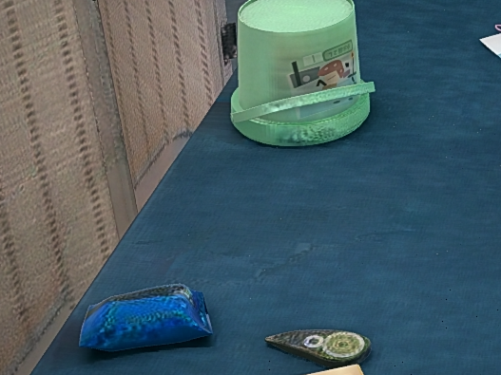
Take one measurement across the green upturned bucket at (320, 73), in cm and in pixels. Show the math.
Real span ≈ 12.6 cm
Endpoints: (238, 73), (359, 73)
Span in pixels = 359 - 238 = 121 px
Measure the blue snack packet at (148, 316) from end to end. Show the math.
Real span ≈ 10.8 cm
Endpoints: (81, 326), (207, 308)
Span in pixels = sqrt((207 - 81)^2 + (326 - 308)^2) = 127 px
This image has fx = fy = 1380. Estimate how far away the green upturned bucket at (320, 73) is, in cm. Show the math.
Distance from the camera = focal length * real span / span in pixels = 1380 * 12.6 / 121 = 143.7 cm
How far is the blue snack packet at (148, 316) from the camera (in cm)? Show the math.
Distance from the camera = focal length * real span / span in pixels = 1380 * 10.8 / 127 = 117.4 cm
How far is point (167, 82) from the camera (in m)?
2.446
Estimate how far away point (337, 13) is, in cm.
141.9
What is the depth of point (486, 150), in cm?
139.8
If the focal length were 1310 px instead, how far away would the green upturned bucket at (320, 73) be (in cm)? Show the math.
Distance from the camera = focal length * real span / span in pixels = 1310 * 12.6 / 121 = 136.4 cm
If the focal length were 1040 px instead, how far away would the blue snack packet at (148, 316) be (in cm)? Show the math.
Distance from the camera = focal length * real span / span in pixels = 1040 * 10.8 / 127 = 88.4 cm
